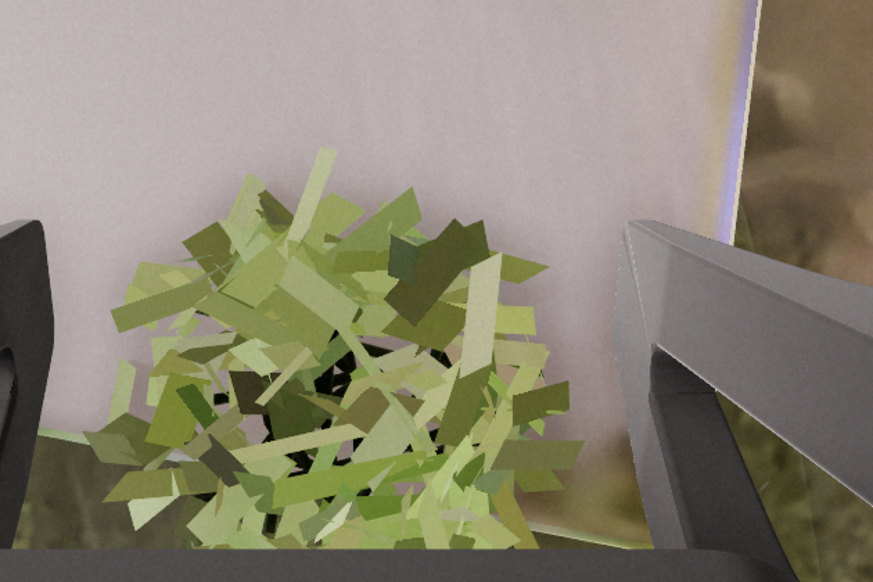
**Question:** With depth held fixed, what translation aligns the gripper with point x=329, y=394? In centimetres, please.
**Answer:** 0 centimetres left, 2 centimetres down.

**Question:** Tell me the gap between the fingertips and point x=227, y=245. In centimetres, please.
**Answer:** 2 centimetres.

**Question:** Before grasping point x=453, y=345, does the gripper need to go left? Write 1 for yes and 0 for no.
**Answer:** 0

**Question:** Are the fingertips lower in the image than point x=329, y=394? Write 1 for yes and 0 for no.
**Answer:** 0.

